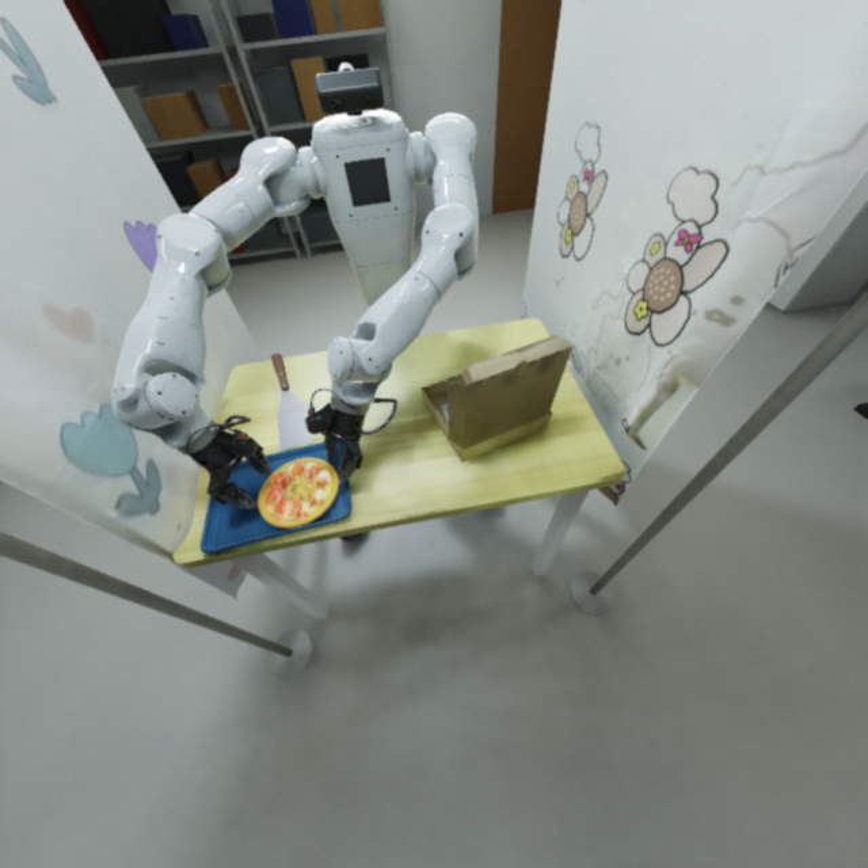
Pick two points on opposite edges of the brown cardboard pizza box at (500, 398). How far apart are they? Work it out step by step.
Physical span ≈ 30.0 cm
Endpoints: (438, 425), (564, 372)
Span in the image = √((564 − 438)² + (425 − 372)²) = 137 px
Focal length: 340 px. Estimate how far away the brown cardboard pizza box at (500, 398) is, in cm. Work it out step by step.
Distance = focal length × physical span / span in the image = 340 × 30.0 / 137 = 74.5 cm
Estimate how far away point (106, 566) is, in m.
1.47
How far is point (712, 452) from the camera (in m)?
1.60
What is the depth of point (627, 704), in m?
1.05
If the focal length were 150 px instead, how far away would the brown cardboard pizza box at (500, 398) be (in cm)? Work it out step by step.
Distance = focal length × physical span / span in the image = 150 × 30.0 / 137 = 32.8 cm
